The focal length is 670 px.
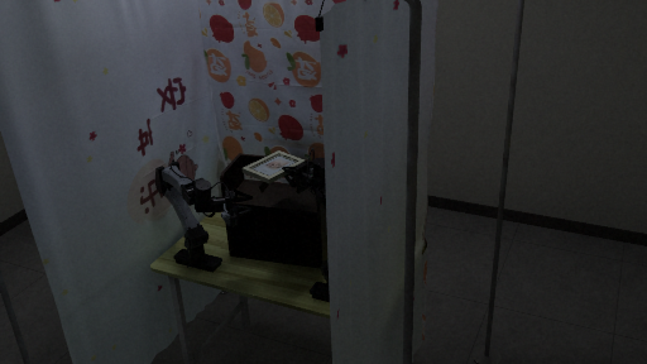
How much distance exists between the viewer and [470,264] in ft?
12.800

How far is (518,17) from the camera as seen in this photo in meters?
2.439

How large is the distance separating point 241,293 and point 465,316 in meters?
1.446

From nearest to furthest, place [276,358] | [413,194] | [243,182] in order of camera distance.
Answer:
[413,194]
[243,182]
[276,358]

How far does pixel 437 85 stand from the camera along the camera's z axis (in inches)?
161.85

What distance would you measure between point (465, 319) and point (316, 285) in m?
1.267

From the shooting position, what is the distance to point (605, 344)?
3268 millimetres

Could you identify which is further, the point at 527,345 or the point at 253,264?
the point at 527,345

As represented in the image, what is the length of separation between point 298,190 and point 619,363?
1864mm

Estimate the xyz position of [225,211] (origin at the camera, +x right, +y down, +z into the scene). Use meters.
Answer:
(-0.356, 0.108, 2.421)

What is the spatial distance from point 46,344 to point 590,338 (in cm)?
276.6

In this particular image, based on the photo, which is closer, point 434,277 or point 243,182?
point 243,182

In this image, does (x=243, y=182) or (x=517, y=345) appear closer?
(x=243, y=182)

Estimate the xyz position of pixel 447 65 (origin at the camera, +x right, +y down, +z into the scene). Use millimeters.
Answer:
(753, -707, 4026)

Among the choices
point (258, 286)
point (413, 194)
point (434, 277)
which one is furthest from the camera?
point (434, 277)

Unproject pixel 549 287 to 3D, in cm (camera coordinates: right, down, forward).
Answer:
(124.8, 58.4, 368.2)

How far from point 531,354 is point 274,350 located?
1255 mm

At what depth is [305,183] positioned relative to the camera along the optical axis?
7.774ft

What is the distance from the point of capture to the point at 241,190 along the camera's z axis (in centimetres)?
272.2

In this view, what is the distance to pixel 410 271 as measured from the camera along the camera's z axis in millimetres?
1563

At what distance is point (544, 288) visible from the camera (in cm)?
367.4

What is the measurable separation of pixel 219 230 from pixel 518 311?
5.459ft

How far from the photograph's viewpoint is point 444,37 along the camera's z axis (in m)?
3.959
